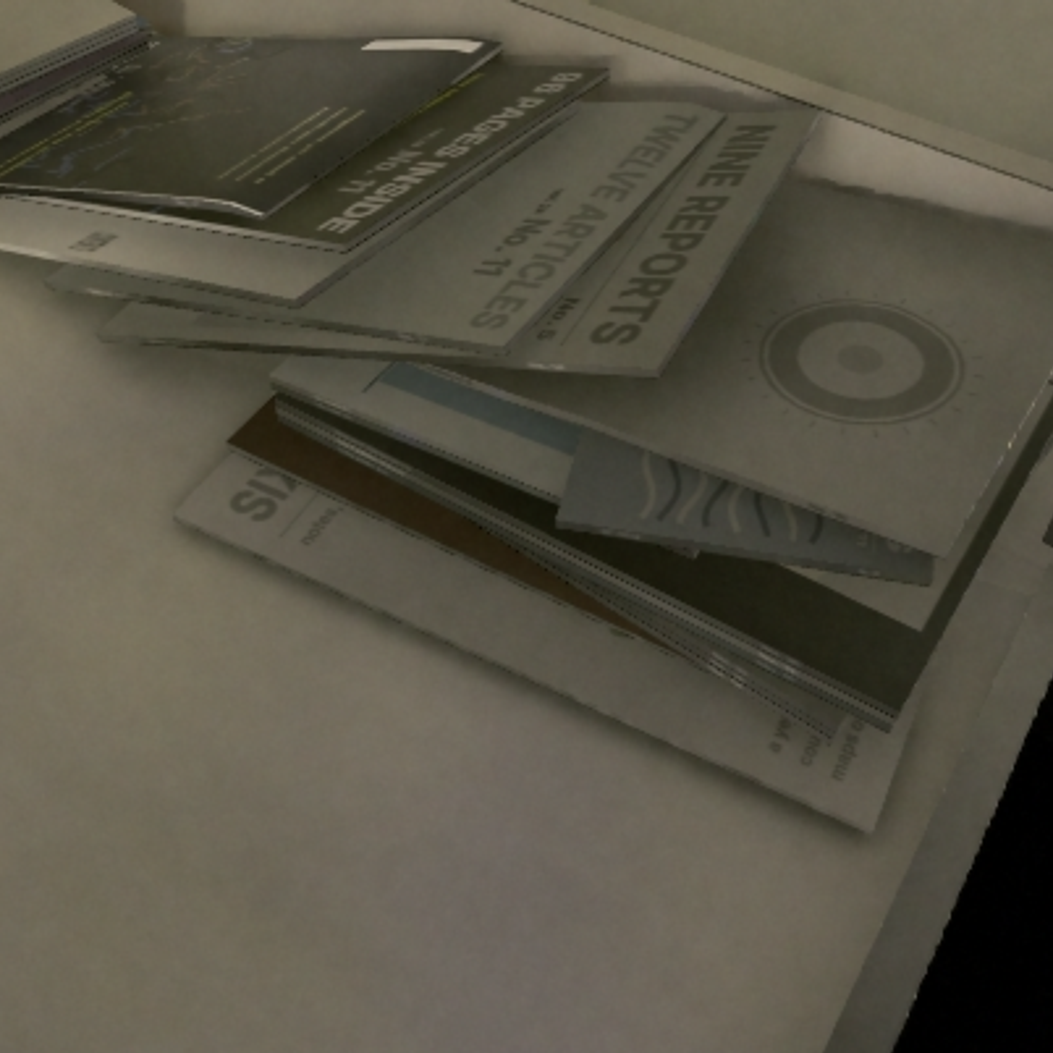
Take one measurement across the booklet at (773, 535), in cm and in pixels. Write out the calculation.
Physical span: about 13.7 cm
Edges: (568, 477), (932, 580)
Span in the image = sqrt((932 - 568)^2 + (580 - 477)^2) = 378 px
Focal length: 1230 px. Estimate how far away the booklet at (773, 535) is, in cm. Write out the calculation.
Distance = focal length * physical span / span in the image = 1230 * 13.7 / 378 = 44.6 cm
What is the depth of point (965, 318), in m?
0.518
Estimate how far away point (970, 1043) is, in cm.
89.6
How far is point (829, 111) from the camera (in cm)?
58.6
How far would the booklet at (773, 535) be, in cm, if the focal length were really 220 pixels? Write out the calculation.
Distance = focal length * physical span / span in the image = 220 * 13.7 / 378 = 8.0 cm
